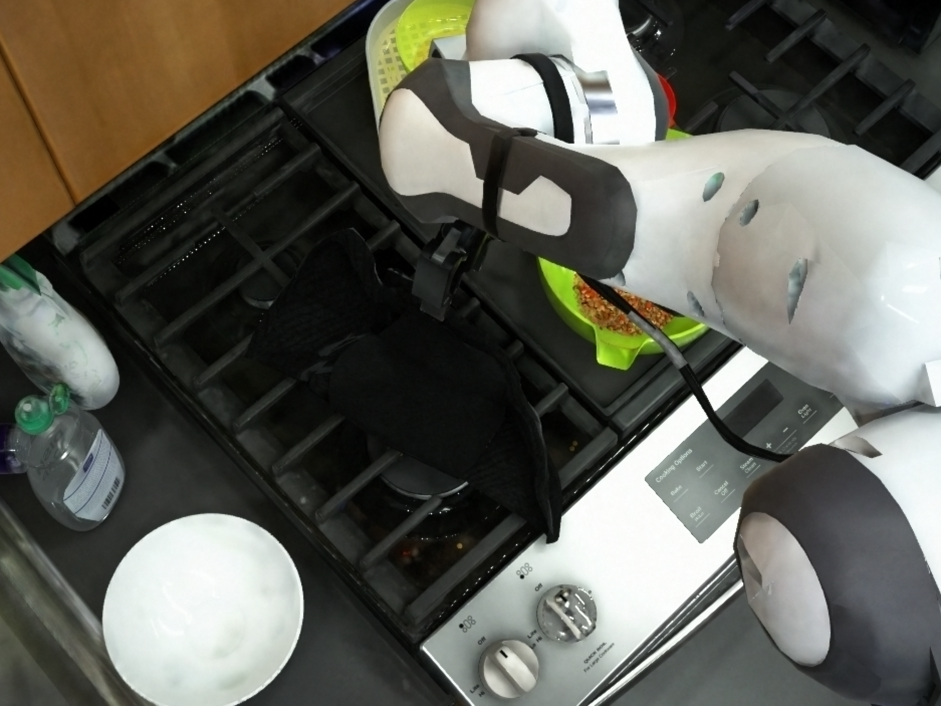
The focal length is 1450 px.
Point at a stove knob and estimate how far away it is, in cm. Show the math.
Pixel: (562, 609)
Edge pixels: (536, 614), (596, 614)
Size in pixels = 596 - 536 = 60 px
True size ≈ 5.2 cm
Distance from the camera = focal length · true size / size in pixels = 1450 · 5.2 / 60 = 125.7 cm
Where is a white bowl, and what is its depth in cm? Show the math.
Pixel: (171, 611)
Edge pixels: (102, 609), (303, 609)
Size in pixels = 303 - 102 = 201 px
True size ≈ 17.5 cm
Distance from the camera = focal length · true size / size in pixels = 1450 · 17.5 / 201 = 126.2 cm
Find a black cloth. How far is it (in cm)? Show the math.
Pixel: (473, 393)
Edge pixels: (396, 450), (474, 326)
Size in pixels = √((474 - 396)² + (450 - 326)²) = 146 px
True size ≈ 13.0 cm
Distance from the camera = focal length · true size / size in pixels = 1450 · 13.0 / 146 = 129.1 cm
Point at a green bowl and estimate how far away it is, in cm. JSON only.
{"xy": [559, 298], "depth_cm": 126.8}
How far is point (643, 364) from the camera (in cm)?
134.4
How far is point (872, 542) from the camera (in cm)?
56.7
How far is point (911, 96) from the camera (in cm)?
147.1
